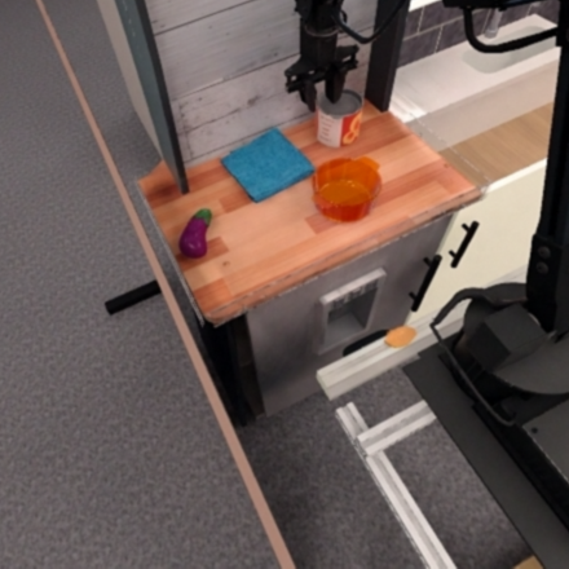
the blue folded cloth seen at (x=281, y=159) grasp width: 102 millimetres
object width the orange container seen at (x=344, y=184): 89 millimetres
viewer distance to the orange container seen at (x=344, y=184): 618 millimetres
